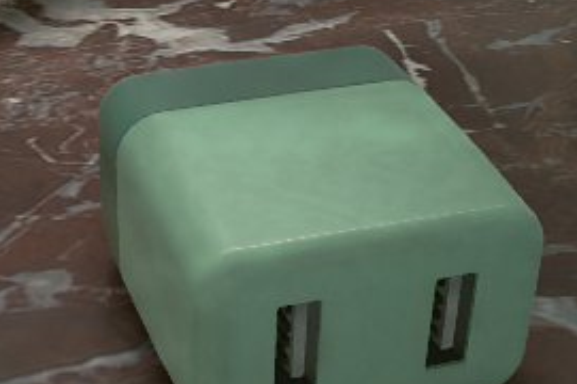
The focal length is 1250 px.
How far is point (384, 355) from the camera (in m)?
0.14
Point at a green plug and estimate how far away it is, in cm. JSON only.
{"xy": [292, 233], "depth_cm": 12.9}
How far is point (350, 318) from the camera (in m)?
0.13
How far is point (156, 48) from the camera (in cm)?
23.1
